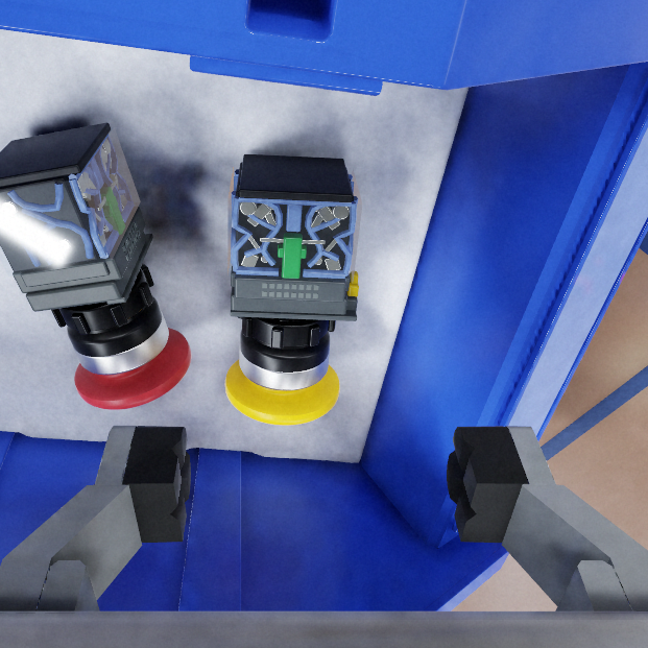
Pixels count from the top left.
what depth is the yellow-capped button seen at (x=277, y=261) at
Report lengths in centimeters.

18.9 centimeters

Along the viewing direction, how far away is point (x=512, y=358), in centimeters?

20.1 centimeters

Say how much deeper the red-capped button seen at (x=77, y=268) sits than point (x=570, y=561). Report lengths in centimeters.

6.1 centimeters

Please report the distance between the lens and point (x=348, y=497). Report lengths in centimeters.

26.3 centimeters

